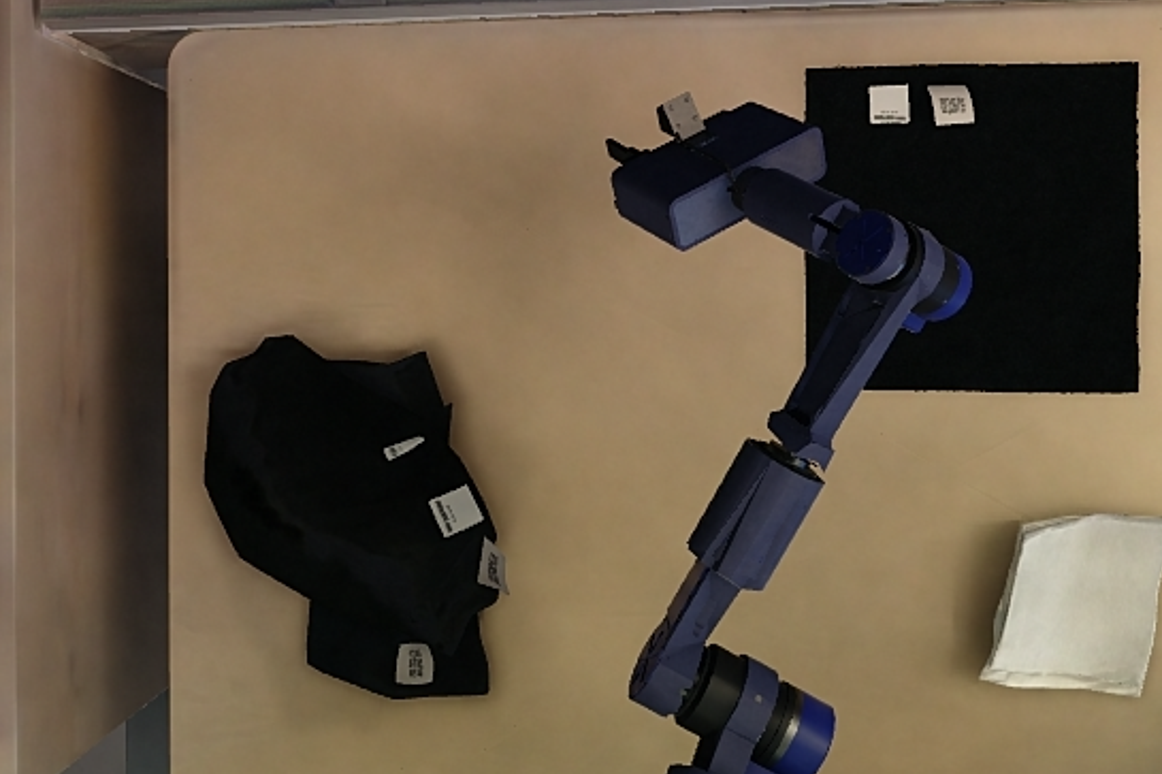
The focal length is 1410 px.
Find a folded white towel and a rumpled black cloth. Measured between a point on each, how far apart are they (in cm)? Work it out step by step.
Folded white towel: at (1086, 581), depth ≈ 129.9 cm
Rumpled black cloth: at (395, 651), depth ≈ 136.6 cm
Gap in the image plane ≈ 64.8 cm
Depth gap = 136.6 − 129.9 = 6.7 cm
Total distance = √(gap in the image plane² + depth gap²) = √(64.8² + 6.7²) = 65.1 cm
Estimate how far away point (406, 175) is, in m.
1.393
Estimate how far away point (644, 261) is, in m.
1.366
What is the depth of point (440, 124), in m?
1.391
